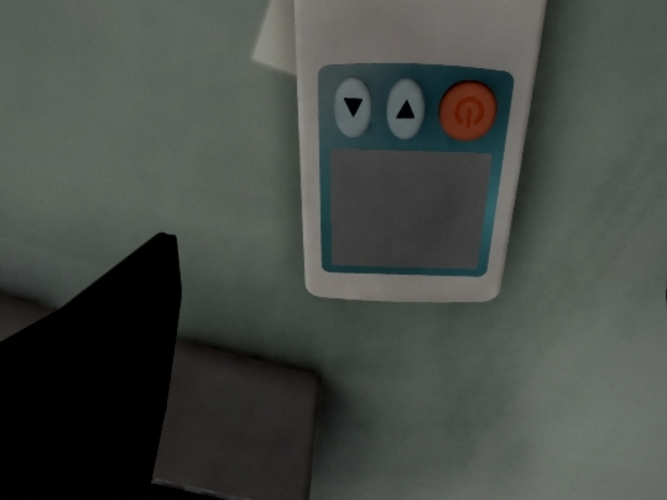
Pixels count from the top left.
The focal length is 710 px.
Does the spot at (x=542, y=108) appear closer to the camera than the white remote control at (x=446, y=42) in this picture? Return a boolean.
False
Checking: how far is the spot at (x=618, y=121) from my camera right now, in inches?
~7.5 in
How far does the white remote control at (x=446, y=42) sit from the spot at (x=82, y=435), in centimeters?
~11.5 cm
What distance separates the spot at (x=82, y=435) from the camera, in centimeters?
~8.8 cm
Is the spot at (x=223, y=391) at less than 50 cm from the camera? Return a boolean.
True
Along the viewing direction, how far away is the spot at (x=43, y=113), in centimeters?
~20.2 cm
